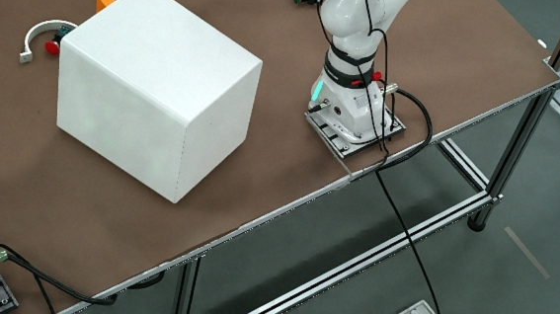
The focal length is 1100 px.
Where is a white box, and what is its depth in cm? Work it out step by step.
Pixel: (155, 126)
Edges: (70, 31), (237, 146)
Size in the image = √((237 − 70)² + (146 − 31)²) = 203 px
Real size ≈ 47.9 cm
Depth = focal length × real size ÷ size in the image = 1100 × 47.9 ÷ 203 = 259.6 cm
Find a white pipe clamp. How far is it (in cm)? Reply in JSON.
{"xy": [56, 23], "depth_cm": 278.8}
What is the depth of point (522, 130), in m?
3.257
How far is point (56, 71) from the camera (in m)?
2.714
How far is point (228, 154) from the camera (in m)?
2.620
